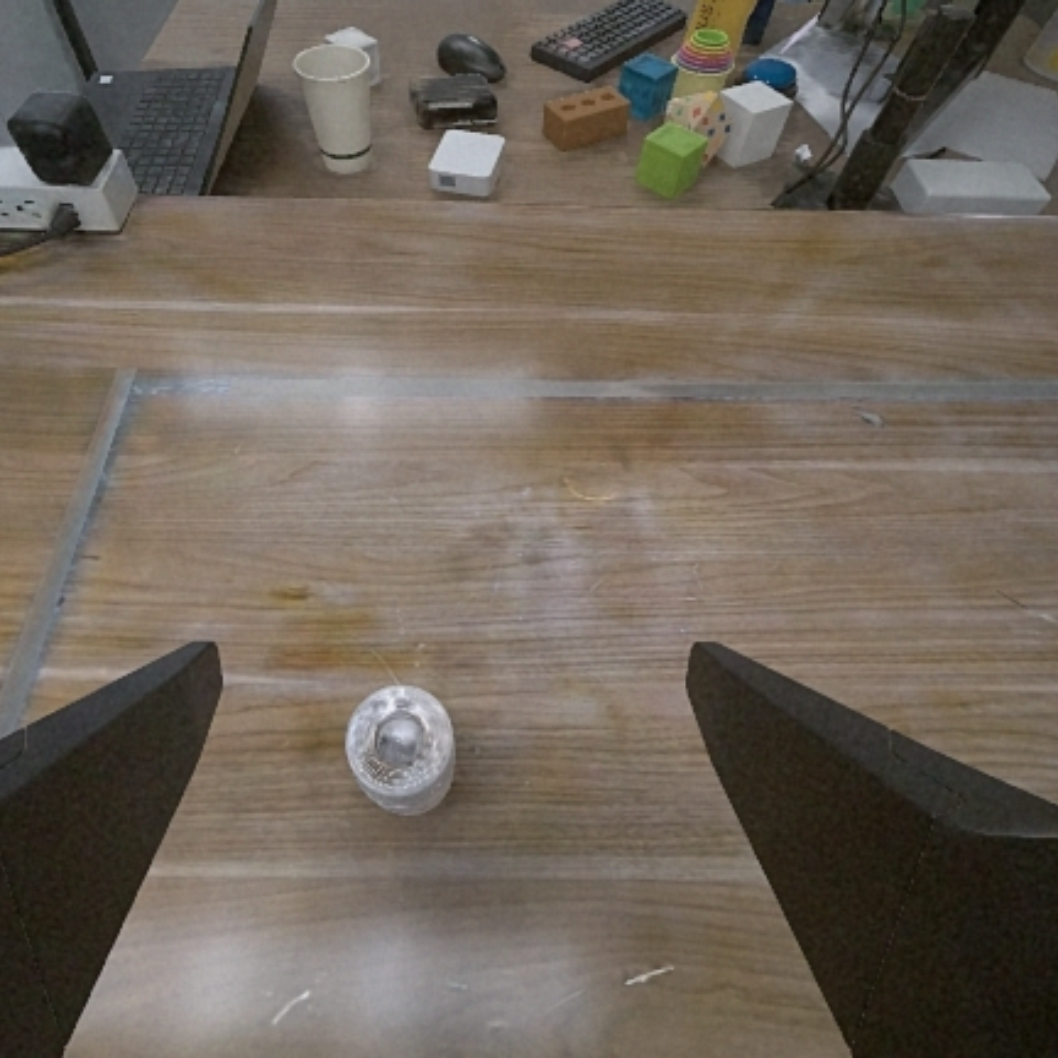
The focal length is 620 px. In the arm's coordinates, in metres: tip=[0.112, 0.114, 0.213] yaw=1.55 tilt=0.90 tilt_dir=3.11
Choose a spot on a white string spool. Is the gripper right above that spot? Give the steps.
White string spool: pixel (400, 723)
Spot straight below the gripper: (438, 821)
Offset right in the image ≈ -0.019 m
Offset up in the image ≈ 0.032 m
Image right, in the arm's axes = (cos(yaw), sin(yaw)) = (cos(1.55), sin(1.55)) = (0.021, 1.000)
Image up, in the arm's axes = (-sin(yaw), cos(yaw)) = (-1.000, 0.021)
Move = offset right · image right + offset up · image up = -0.019 · (0.021, 1.000) + 0.032 · (-1.000, 0.021) = (-0.032, -0.018) m
Goal = tip + move = (0.112, 0.114) + (-0.032, -0.018) = (0.080, 0.096) m
Distance to move = √((-0.032)² + (-0.018)²) = 0.037 m
Lined up (within 0.02 m)? 0.037 ≥ 0.02, so no
